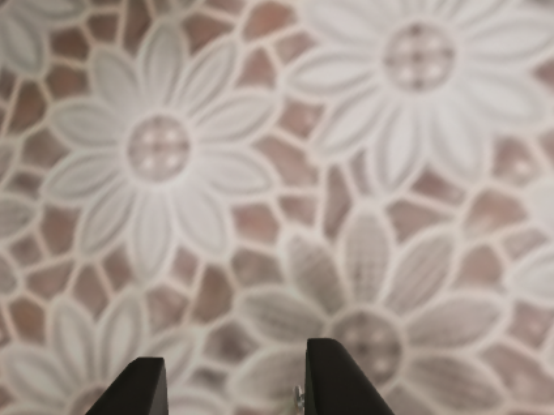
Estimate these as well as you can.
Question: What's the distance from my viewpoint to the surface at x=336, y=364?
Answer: 9.4 cm.

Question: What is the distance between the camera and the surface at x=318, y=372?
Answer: 9.2 cm, roughly.

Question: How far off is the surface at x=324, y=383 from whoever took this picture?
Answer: Somewhere near 9.0 cm.

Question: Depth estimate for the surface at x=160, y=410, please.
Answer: Approximately 10.0 cm.

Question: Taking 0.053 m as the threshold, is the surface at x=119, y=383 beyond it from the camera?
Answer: Yes.

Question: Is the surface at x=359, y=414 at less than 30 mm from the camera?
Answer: No.

